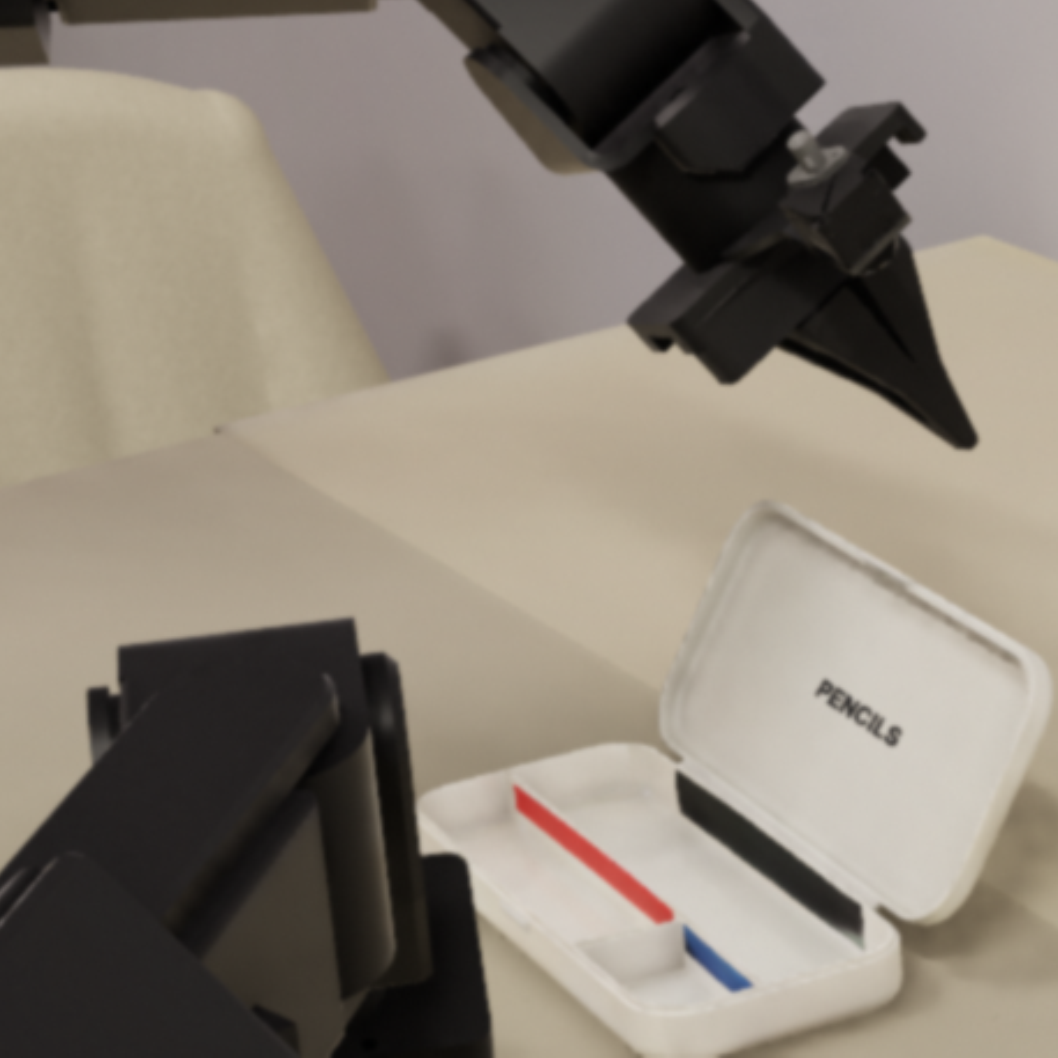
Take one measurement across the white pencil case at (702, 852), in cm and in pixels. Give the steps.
Physical size ≈ 17.0 cm
Opposite edges: (562, 987), (958, 609)
Size in pixels = sqrt((958 - 562)^2 + (987 - 609)^2) = 547 px
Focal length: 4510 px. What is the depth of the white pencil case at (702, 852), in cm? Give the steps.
Distance = focal length * physical size / size in pixels = 4510 * 17.0 / 547 = 140.2 cm
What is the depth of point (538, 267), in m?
2.72
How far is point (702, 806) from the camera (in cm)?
145.4
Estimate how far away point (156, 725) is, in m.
1.01
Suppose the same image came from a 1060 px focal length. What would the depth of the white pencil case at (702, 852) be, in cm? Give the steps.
Distance = focal length * physical size / size in pixels = 1060 * 17.0 / 547 = 32.9 cm
